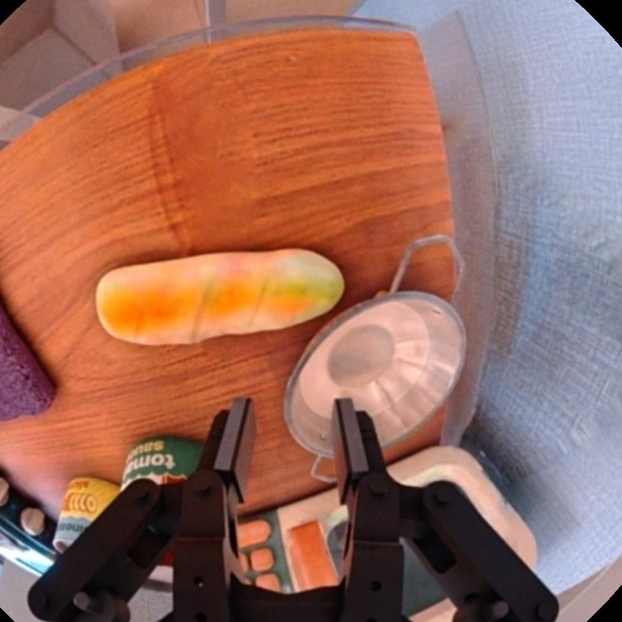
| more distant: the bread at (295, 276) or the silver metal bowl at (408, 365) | the silver metal bowl |
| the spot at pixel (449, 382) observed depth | 147 millimetres |
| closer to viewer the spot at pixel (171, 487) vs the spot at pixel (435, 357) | the spot at pixel (171, 487) |
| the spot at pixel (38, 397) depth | 97 millimetres |
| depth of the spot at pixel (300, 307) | 107 millimetres |
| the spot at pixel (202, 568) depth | 41 millimetres |
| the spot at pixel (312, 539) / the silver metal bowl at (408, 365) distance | 138 millimetres |
